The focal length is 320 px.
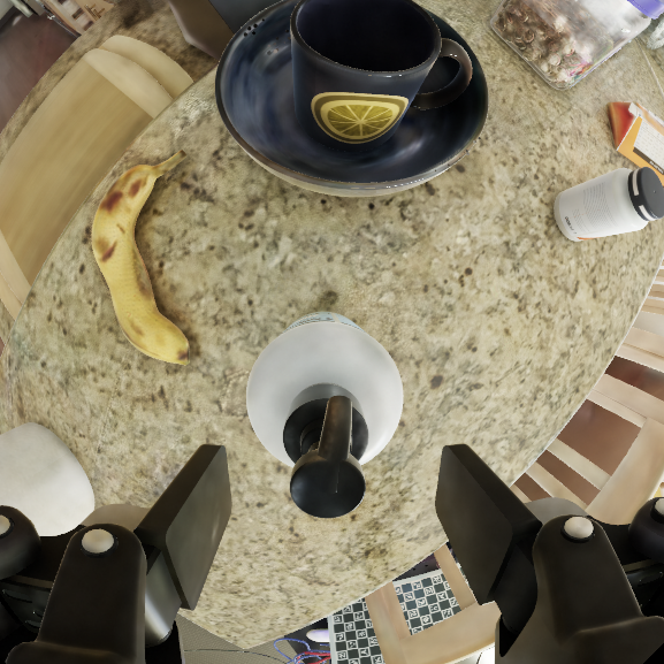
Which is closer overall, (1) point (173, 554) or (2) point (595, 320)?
(1) point (173, 554)

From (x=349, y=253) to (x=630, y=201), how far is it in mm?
226

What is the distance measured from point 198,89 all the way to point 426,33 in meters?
0.203

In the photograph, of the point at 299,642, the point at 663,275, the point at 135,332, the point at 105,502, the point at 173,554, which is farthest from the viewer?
the point at 299,642

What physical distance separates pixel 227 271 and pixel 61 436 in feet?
0.863

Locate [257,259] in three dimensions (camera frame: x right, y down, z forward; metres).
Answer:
(-0.056, -0.055, 0.235)

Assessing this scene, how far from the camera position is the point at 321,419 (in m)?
0.095

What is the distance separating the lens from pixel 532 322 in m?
0.247

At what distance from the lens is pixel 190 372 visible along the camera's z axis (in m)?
0.242

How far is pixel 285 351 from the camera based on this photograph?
0.396ft

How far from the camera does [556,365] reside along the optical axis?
0.829ft

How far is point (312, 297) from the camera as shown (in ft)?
0.785

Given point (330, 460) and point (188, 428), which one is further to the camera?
point (188, 428)

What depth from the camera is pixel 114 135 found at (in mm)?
287

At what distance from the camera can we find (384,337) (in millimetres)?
244

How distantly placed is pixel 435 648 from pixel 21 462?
19.11 inches

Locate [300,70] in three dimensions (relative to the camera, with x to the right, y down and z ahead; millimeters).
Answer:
(-16, -144, 137)
